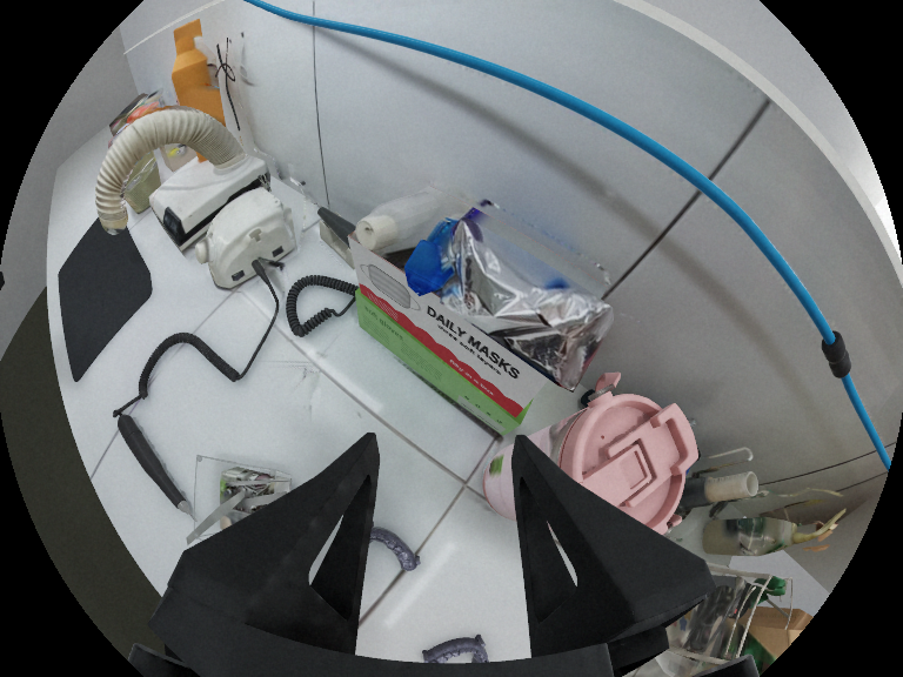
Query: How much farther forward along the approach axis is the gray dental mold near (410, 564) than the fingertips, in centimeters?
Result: 5.4
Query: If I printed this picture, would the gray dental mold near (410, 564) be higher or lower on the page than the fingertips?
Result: lower
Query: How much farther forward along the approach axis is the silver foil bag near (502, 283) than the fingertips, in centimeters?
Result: 11.1
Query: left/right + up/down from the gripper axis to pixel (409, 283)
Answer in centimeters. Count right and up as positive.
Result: (-2.7, 2.0)
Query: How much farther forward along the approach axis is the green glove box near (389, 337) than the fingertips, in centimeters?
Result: 23.8
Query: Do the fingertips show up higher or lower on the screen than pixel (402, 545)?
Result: higher
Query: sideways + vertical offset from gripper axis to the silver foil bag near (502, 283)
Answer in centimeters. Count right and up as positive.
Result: (3.4, 2.7)
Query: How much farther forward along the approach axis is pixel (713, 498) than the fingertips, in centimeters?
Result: 6.4
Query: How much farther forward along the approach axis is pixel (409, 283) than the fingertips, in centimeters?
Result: 13.4
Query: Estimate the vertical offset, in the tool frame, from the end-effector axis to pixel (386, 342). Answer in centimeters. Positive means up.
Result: -8.5
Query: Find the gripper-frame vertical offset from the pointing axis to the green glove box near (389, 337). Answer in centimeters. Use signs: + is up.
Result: -7.2
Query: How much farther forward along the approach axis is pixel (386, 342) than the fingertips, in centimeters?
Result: 25.2
